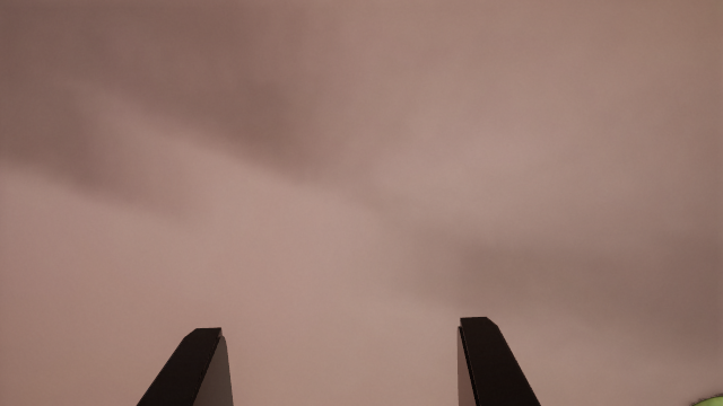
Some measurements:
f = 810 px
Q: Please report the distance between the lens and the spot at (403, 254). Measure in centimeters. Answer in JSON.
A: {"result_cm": 23.2}
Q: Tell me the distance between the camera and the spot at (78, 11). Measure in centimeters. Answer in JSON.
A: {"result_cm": 21.2}
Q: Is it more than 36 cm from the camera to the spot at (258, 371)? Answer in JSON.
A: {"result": false}
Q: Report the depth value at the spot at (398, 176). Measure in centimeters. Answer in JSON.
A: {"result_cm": 22.5}
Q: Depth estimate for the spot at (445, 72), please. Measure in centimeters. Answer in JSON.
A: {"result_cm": 21.8}
